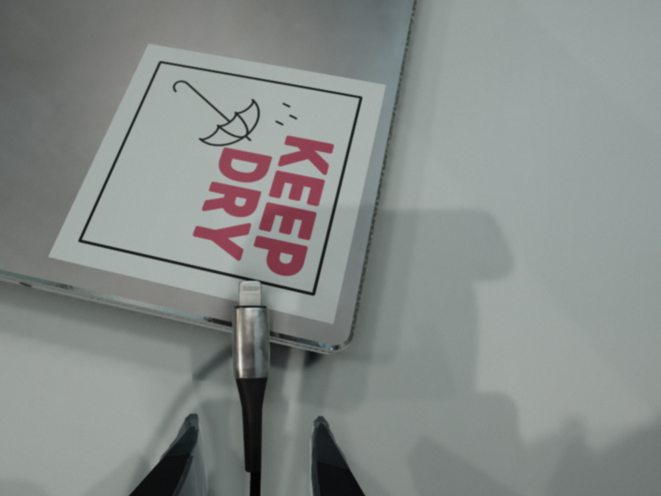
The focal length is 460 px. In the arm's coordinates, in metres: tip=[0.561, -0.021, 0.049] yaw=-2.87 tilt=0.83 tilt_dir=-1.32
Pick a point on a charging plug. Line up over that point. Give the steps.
Charging plug: at (251, 345)
Going straight down, the gripper lands at: (266, 446)
Offset right in the picture ≈ -0.002 m
Offset up in the picture ≈ 0.026 m
Picture right, in the arm's axes = (cos(yaw), sin(yaw)) = (cos(-2.87), sin(-2.87)) = (-0.963, -0.268)
Picture up, in the arm's axes = (-sin(yaw), cos(yaw)) = (0.268, -0.963)
Move = offset right · picture right + offset up · picture up = -0.002 · (-0.963, -0.268) + 0.026 · (0.268, -0.963) = (0.009, -0.025) m
New position = tip + move = (0.561, -0.021) + (0.009, -0.025) = (0.570, -0.046) m
Distance to move = √(0.009² + (-0.025)²) = 0.027 m
Already lined up (within 0.02 m)? 0.027 ≥ 0.02, so no
